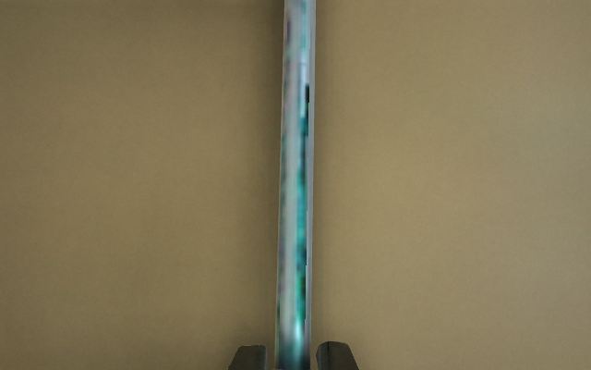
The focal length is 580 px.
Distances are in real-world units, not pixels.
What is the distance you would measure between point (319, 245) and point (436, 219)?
25mm

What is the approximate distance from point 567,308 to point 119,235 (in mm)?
94

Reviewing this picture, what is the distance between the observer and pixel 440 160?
0.12m

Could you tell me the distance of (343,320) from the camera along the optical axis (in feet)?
0.39

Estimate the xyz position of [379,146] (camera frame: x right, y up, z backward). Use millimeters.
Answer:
(18, 8, -124)

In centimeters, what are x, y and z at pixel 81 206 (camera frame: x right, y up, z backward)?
(-4.5, -0.5, -12.0)

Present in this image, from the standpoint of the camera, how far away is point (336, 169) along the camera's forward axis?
12.3 centimetres

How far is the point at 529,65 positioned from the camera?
12.7 centimetres

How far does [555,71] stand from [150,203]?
0.304 ft

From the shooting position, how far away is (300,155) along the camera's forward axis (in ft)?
0.35

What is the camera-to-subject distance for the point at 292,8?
0.375 ft

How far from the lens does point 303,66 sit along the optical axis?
0.11 metres

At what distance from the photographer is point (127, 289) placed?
0.12 meters

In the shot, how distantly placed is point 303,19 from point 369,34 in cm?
2.0

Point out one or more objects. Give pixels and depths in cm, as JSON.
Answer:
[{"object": "thin silver bar", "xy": [300, 178], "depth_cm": 10.6}]
